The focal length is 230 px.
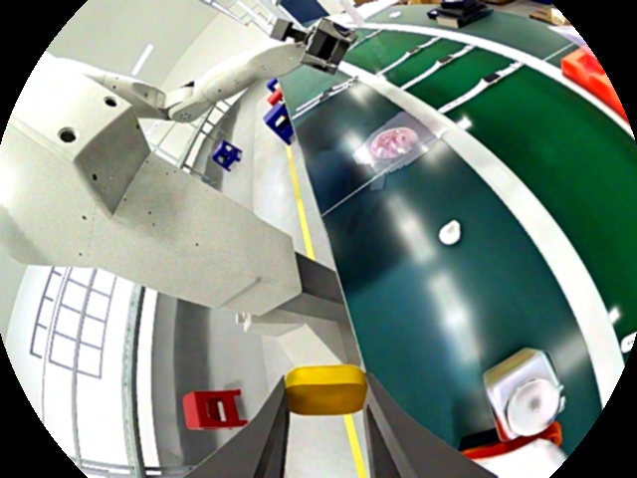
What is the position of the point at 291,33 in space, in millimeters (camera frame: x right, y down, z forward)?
(-50, -375, 296)

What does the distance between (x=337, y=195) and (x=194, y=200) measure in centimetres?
27.0

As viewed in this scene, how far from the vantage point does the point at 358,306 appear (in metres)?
0.32

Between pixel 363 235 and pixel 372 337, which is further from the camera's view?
pixel 363 235

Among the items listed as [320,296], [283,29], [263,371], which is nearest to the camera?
[283,29]

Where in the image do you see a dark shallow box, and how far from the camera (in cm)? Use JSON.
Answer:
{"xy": [440, 12], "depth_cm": 41.5}

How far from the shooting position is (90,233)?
212 millimetres

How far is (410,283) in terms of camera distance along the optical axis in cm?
28.4

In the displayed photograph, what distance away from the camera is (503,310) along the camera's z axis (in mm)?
193

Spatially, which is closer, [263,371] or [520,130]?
[520,130]

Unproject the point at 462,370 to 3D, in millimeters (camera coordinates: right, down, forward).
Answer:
(165, 151, 195)

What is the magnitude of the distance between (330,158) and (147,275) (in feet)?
1.47

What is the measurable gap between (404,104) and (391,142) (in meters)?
0.14

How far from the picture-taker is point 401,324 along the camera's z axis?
26.9cm

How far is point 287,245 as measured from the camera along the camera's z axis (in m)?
0.54

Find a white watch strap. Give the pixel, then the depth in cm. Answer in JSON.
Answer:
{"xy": [471, 46], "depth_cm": 34.5}

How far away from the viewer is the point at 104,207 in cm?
19.8

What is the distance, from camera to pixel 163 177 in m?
0.32

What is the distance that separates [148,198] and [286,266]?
0.31 m
